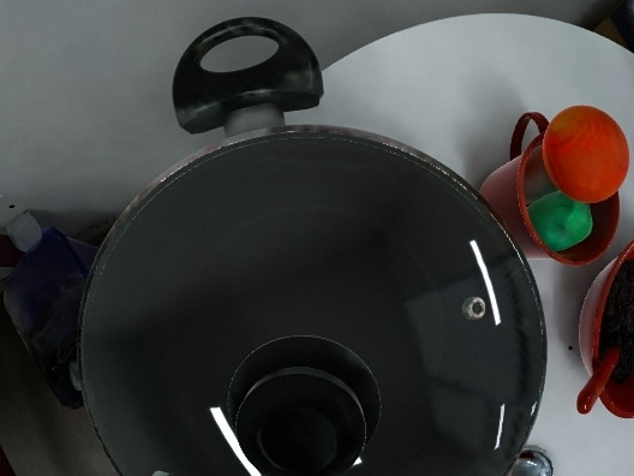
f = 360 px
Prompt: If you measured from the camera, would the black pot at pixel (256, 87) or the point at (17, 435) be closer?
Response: black pot at pixel (256, 87)

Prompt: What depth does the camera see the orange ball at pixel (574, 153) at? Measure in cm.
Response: 15.6

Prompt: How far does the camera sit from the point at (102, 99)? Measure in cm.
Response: 47.4

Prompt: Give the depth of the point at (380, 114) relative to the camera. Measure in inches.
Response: 10.8

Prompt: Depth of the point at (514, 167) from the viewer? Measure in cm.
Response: 20.9

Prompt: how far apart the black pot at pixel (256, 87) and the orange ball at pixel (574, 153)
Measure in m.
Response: 0.173

